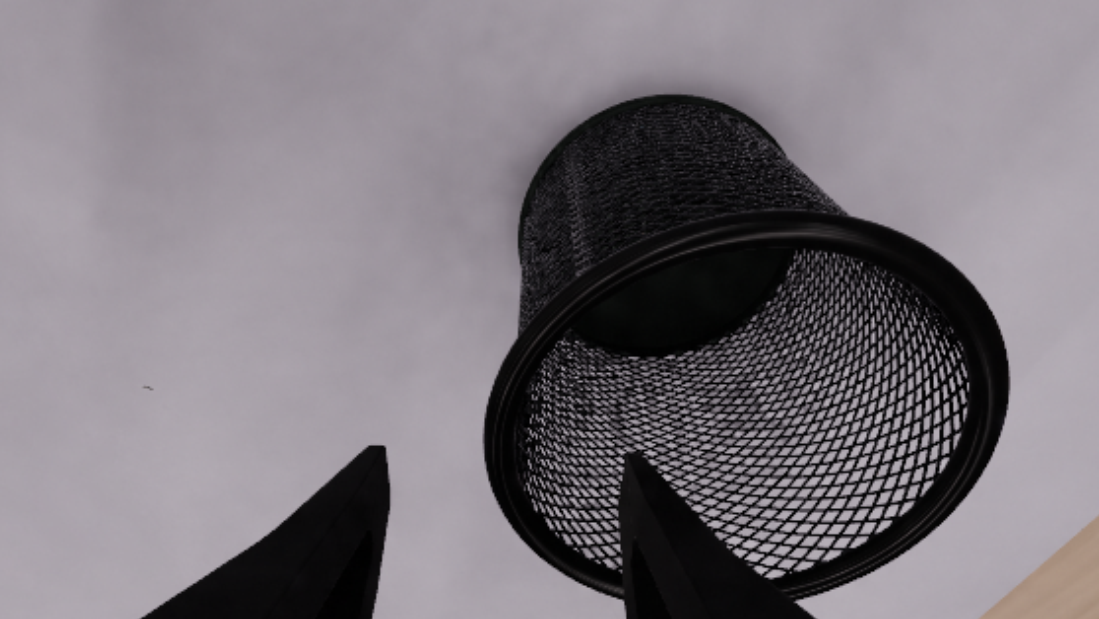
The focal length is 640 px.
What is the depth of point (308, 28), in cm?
17.2
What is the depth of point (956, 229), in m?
0.20
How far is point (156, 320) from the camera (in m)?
0.22
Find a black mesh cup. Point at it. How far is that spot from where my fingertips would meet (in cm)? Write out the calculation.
Where the fingertips would meet: at (504, 475), depth ≈ 11.9 cm
Black mesh cup: at (654, 265), depth ≈ 9.6 cm
Forward = object depth − fingertip depth = 9.6 − 11.9 = -2.3 cm
Right of the fingertips ≈ 2.3 cm
Down from the fingertips ≈ -3.6 cm
Total distance = √(forward² + right² + down²) = √((-2.3)² + 2.3² + (-3.6)²) = 4.9 cm
